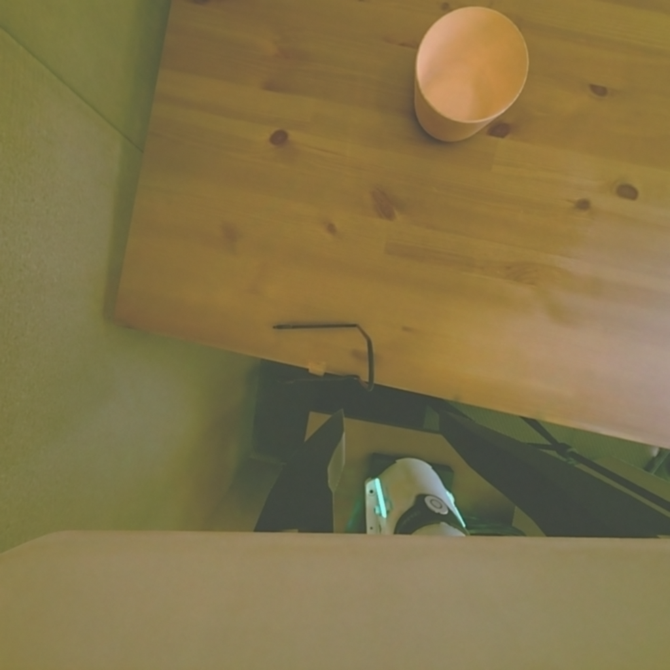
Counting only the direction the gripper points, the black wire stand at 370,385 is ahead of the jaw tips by 0.04m.
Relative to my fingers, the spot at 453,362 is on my right.
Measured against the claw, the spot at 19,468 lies left.
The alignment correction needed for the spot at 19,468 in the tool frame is 0.41m to the left and 0.11m down.
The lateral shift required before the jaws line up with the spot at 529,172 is 0.23m to the right.
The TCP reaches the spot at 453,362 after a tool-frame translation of 0.13m to the right, 0.01m up and 0.17m forward.
